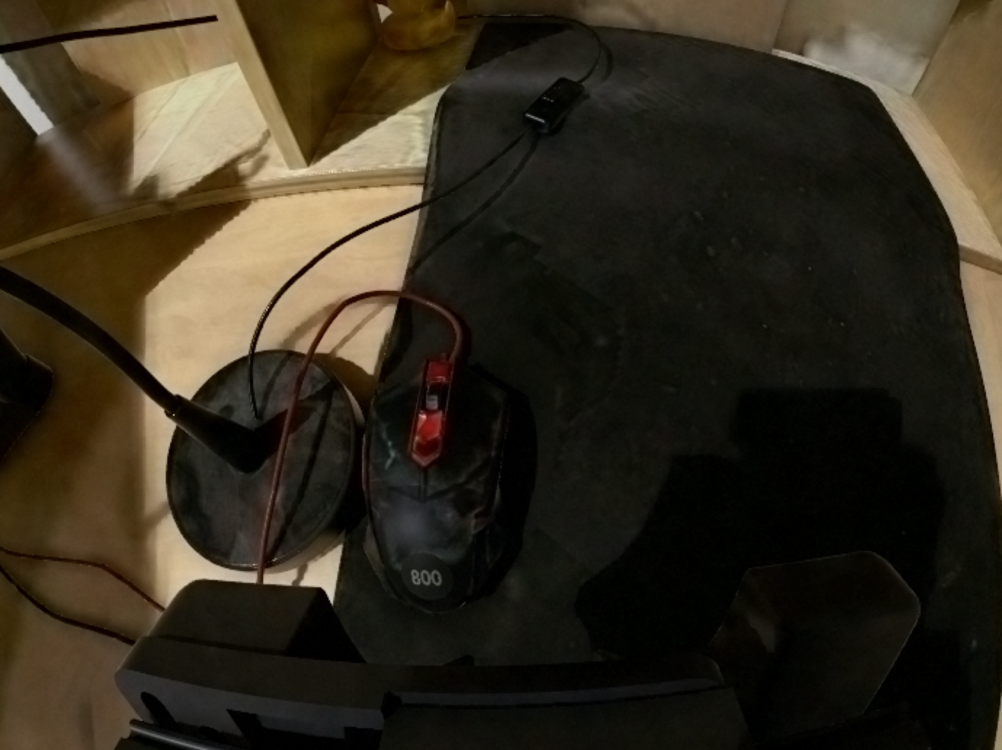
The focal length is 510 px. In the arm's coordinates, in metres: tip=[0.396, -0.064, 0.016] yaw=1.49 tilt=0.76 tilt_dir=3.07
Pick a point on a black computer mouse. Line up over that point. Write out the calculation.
Black computer mouse: at (438, 423)
Where the gripper would land: (533, 646)
Offset right in the image ≈ -0.037 m
Offset up in the image ≈ 0.097 m
Image right, in the arm's axes = (cos(yaw), sin(yaw)) = (cos(1.49), sin(1.49)) = (0.081, 0.997)
Image up, in the arm's axes = (-sin(yaw), cos(yaw)) = (-0.997, 0.081)
Move = offset right × image right + offset up × image up = -0.037 × (0.081, 0.997) + 0.097 × (-0.997, 0.081) = (-0.100, -0.029) m
New position = tip + move = (0.396, -0.064) + (-0.100, -0.029) = (0.296, -0.093) m
Length of the move = √((-0.100)² + (-0.029)²) = 0.104 m
Lined up already (within 0.02 m)? 0.104 ≥ 0.02, so no
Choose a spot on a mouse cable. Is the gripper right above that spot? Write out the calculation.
Mouse cable: at (277, 477)
Where the gripper would land: (533, 646)
Offset right in the image ≈ -0.111 m
Offset up in the image ≈ 0.073 m
Image right, in the arm's axes = (cos(yaw), sin(yaw)) = (cos(1.49), sin(1.49)) = (0.081, 0.997)
Image up, in the arm's axes = (-sin(yaw), cos(yaw)) = (-0.997, 0.081)
Move = offset right × image right + offset up × image up = -0.111 × (0.081, 0.997) + 0.073 × (-0.997, 0.081) = (-0.082, -0.105) m
New position = tip + move = (0.396, -0.064) + (-0.082, -0.105) = (0.314, -0.169) m
Length of the move = √((-0.082)² + (-0.105)²) = 0.133 m
Lined up (within 0.02 m)? 0.133 ≥ 0.02, so no
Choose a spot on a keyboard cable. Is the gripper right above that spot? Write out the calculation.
Keyboard cable: at (85, 627)
Where the gripper would land: (533, 646)
Offset right in the image ≈ -0.273 m
Offset up in the image ≈ -0.013 m (measured parallel to the ground, though from here the point appears above the landing spot)
Image right, in the arm's axes = (cos(yaw), sin(yaw)) = (cos(1.49), sin(1.49)) = (0.081, 0.997)
Image up, in the arm's axes = (-sin(yaw), cos(yaw)) = (-0.997, 0.081)
Move = offset right × image right + offset up × image up = -0.273 × (0.081, 0.997) + (-0.013) × (-0.997, 0.081) = (-0.009, -0.273) m
New position = tip + move = (0.396, -0.064) + (-0.009, -0.273) = (0.387, -0.337) m
Length of the move = √((-0.009)² + (-0.273)²) = 0.273 m
Lined up (within 0.02 m)? 0.273 ≥ 0.02, so no
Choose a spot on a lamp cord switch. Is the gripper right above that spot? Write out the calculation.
Lamp cord switch: at (544, 108)
Where the gripper would land: (533, 646)
Offset right in the image ≈ 0.022 m
Offset up in the image ≈ 0.304 m
Image right, in the arm's axes = (cos(yaw), sin(yaw)) = (cos(1.49), sin(1.49)) = (0.081, 0.997)
Image up, in the arm's axes = (-sin(yaw), cos(yaw)) = (-0.997, 0.081)
Move = offset right × image right + offset up × image up = 0.022 × (0.081, 0.997) + 0.304 × (-0.997, 0.081) = (-0.301, 0.047) m
New position = tip + move = (0.396, -0.064) + (-0.301, 0.047) = (0.095, -0.017) m
Length of the move = √((-0.301)² + 0.047²) = 0.305 m
Lined up (within 0.02 m)? 0.305 ≥ 0.02, so no
